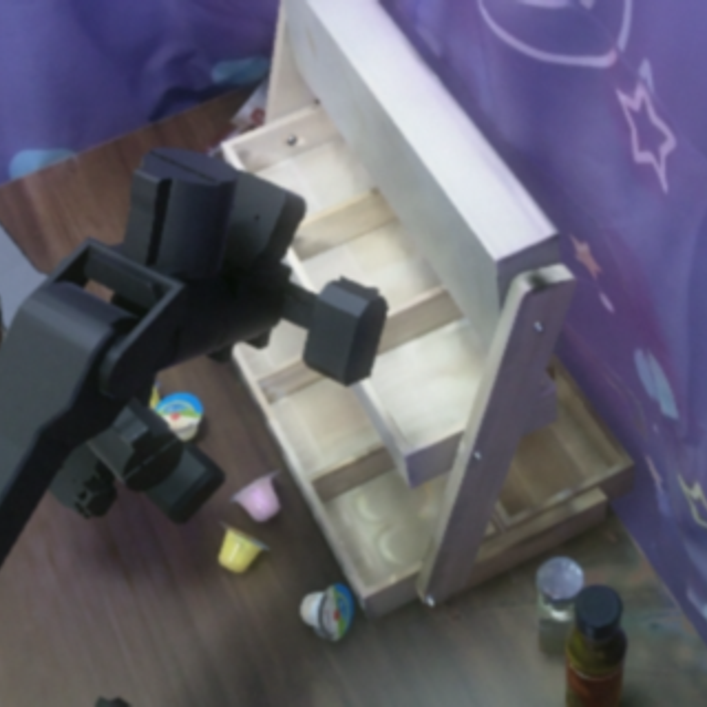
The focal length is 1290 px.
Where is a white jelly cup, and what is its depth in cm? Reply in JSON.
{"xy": [330, 604], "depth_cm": 113.7}
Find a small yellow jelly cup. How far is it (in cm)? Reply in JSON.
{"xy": [239, 546], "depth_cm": 118.3}
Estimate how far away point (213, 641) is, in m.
1.167
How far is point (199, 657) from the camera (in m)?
1.159
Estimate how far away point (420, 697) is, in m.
1.113
